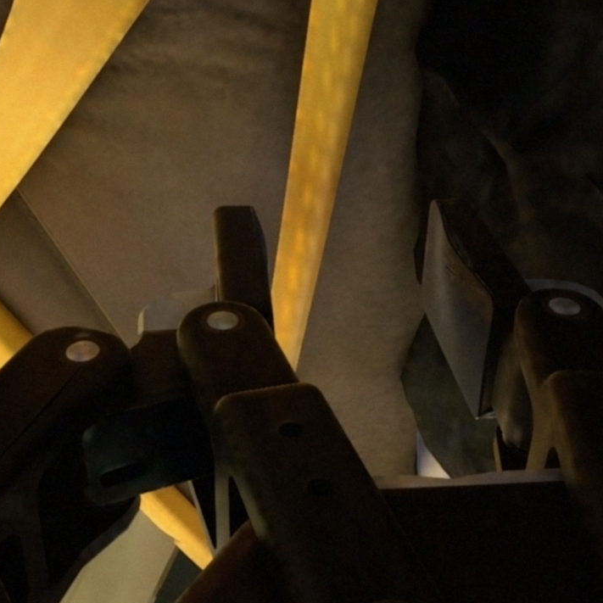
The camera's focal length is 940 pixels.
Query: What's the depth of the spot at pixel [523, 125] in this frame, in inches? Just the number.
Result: 7.2
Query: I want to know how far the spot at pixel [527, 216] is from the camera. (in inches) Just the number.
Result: 7.2
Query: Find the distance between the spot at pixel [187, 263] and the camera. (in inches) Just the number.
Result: 9.1
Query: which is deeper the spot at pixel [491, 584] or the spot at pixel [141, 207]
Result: spot at pixel [141, 207]
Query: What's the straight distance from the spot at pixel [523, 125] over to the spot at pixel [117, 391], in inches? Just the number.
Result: 4.1
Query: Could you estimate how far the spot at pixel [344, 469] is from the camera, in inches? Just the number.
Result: 3.6
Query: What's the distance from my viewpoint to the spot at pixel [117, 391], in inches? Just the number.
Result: 4.5
